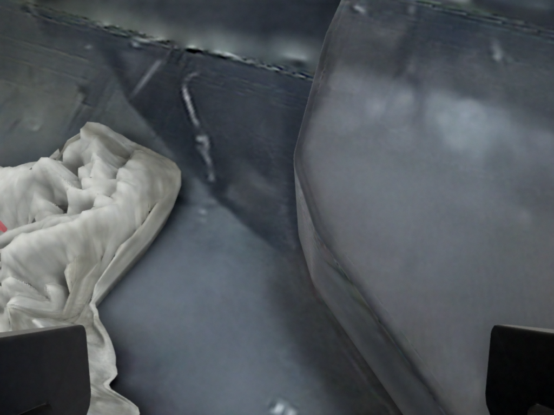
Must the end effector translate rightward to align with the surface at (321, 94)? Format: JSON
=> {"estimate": true}
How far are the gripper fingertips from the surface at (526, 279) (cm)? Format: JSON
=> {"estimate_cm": 7.1}
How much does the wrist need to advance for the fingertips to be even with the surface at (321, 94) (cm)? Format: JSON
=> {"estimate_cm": 7.3}
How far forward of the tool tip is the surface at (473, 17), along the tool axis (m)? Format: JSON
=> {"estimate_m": 0.087}
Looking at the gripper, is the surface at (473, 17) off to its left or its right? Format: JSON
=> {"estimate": "right"}
